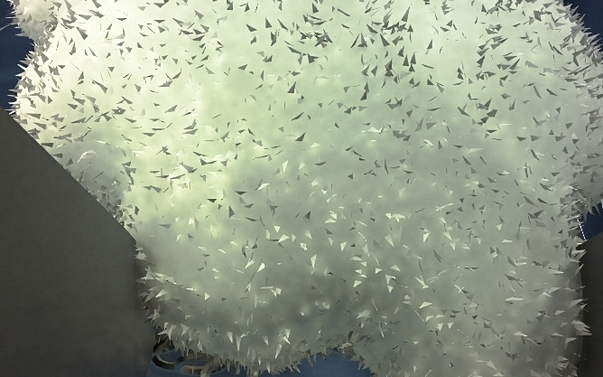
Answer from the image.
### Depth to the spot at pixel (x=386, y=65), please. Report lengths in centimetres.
~7.4 centimetres.

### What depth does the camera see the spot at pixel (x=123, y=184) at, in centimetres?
~7.8 centimetres.

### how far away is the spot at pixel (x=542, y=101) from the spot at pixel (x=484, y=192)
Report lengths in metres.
~0.017 metres.

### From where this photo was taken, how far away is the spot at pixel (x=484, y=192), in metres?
~0.073 metres.

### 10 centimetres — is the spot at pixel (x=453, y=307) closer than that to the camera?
Yes.

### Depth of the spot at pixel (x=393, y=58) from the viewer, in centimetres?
~7.5 centimetres.

